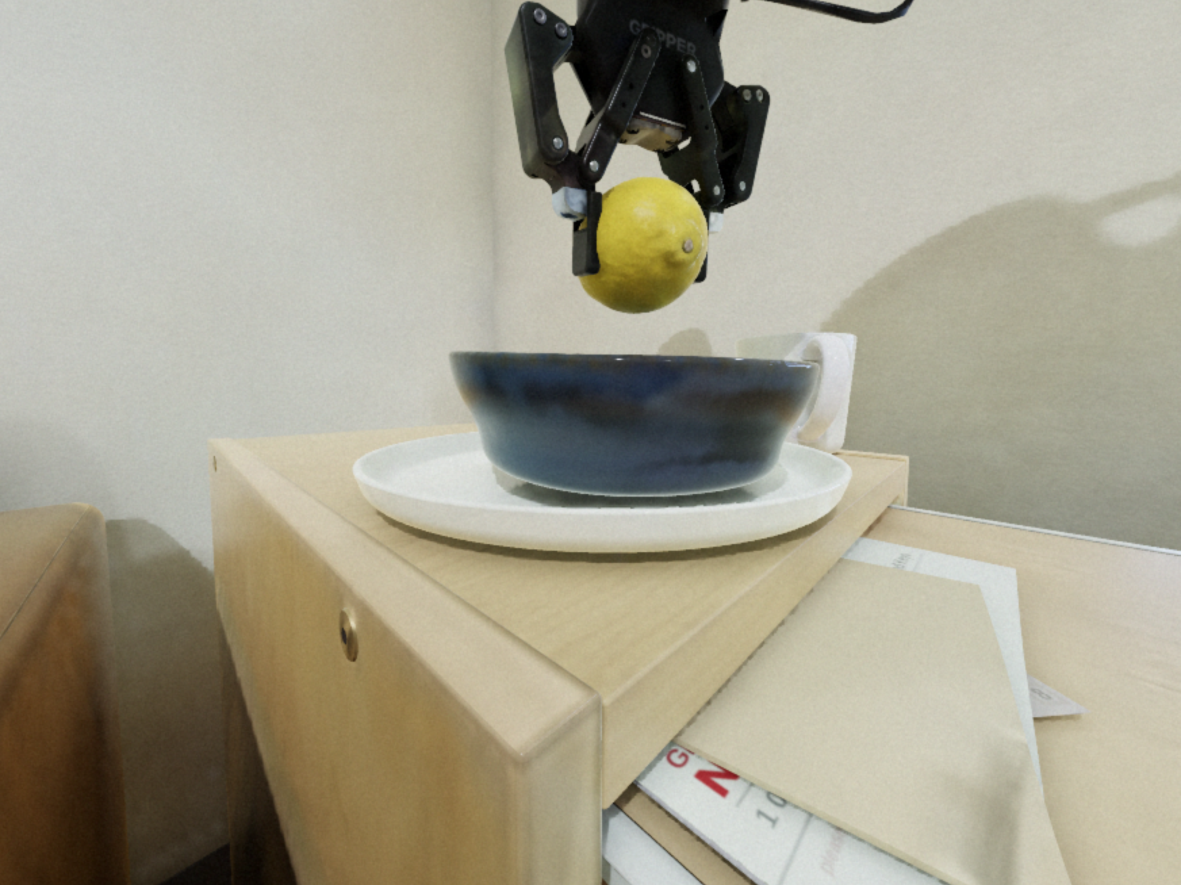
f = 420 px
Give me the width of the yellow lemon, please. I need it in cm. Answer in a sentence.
A grasp on the yellow lemon requires a jaw opening of about 5.5cm.
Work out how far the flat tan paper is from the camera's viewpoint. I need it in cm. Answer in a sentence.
The flat tan paper appears at a camera distance of 10.7cm.
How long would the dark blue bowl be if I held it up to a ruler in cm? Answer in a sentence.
The estimated length of the dark blue bowl is 13.2cm.
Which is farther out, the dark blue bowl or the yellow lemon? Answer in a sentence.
Between the yellow lemon and the dark blue bowl, the one that lies farther from the camera is the yellow lemon.
